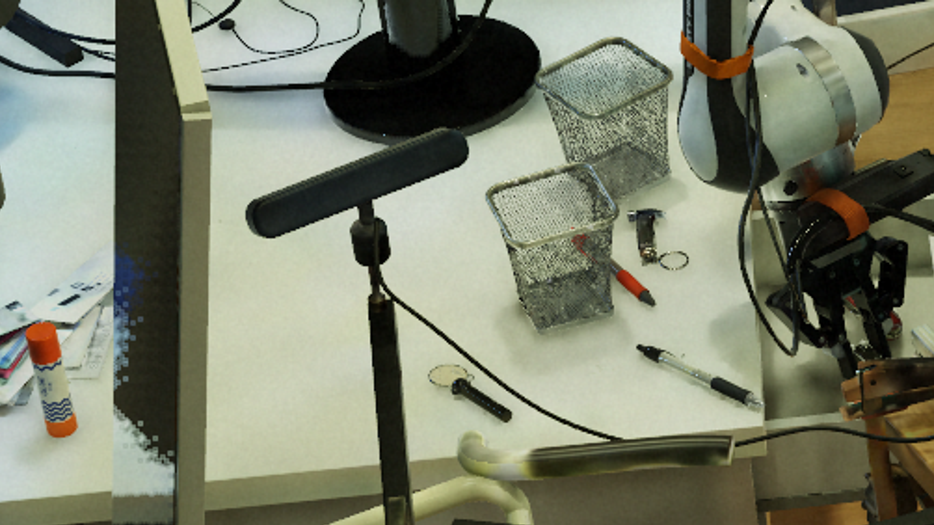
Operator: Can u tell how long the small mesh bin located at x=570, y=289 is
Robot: Somewhere around 14 centimetres.
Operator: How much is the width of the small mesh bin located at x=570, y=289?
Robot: I'd say 9 centimetres.
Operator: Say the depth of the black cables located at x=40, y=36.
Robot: Its depth is about 492 centimetres.
